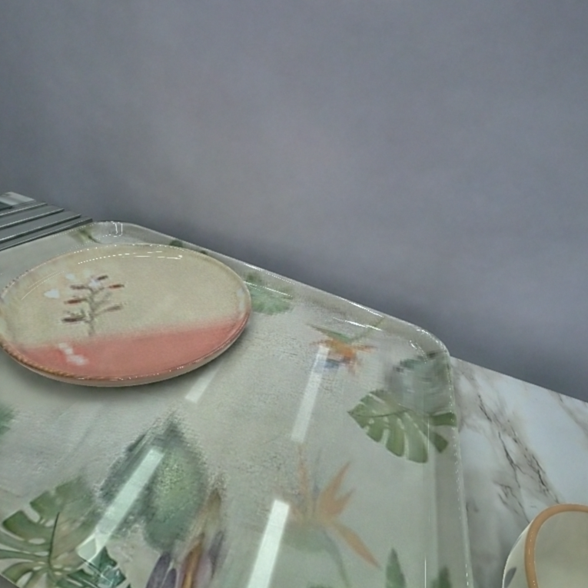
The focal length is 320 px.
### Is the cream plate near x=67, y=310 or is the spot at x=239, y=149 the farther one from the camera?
spot at x=239, y=149

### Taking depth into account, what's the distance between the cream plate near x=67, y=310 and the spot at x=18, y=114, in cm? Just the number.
33.4

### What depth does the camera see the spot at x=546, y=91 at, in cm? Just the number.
26.7

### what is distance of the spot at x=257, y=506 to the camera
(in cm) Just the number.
19.1

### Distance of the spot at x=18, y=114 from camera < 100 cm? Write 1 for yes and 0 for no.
1

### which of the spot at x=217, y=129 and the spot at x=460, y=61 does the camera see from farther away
spot at x=217, y=129

